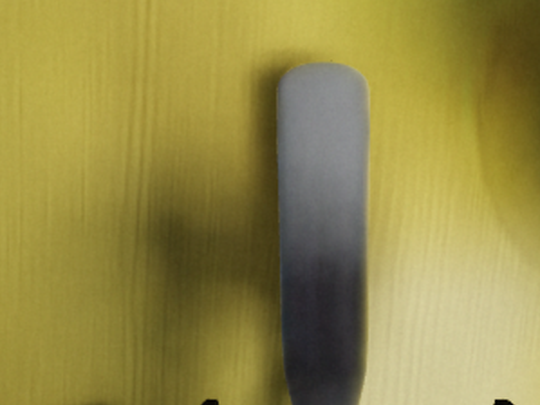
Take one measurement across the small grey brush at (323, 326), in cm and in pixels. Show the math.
Actual size ≈ 3.4 cm
Opposite edges: (282, 326), (368, 326)
Size in pixels = 368 - 282 = 86 px
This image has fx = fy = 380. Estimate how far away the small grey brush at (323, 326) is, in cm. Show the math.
Distance = focal length · actual size / size in pixels = 380 · 3.4 / 86 = 15.0 cm
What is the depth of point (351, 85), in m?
0.140
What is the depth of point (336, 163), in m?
0.141
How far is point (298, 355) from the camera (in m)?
0.147
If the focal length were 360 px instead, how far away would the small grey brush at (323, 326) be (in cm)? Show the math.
Distance = focal length · actual size / size in pixels = 360 · 3.4 / 86 = 14.2 cm
